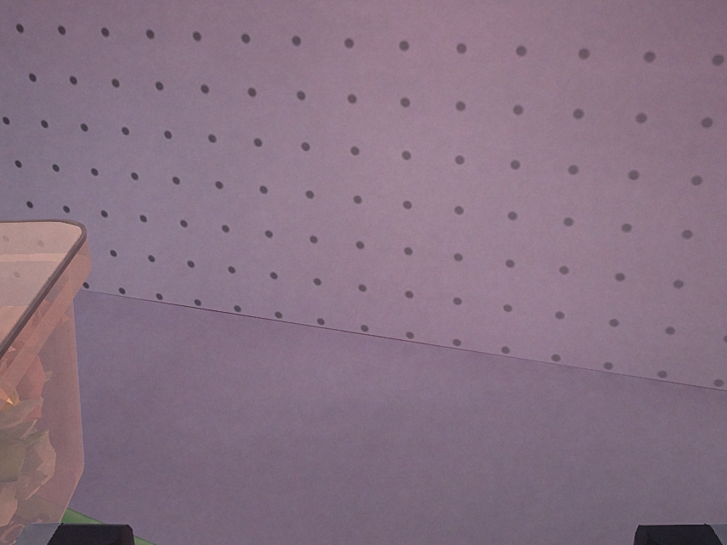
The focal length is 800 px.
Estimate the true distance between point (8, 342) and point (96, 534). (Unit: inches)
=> 1.4
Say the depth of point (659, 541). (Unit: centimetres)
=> 11.2
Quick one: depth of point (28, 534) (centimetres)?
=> 11.4
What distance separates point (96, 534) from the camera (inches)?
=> 4.5
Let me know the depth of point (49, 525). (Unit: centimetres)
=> 11.7
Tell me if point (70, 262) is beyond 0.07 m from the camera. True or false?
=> true
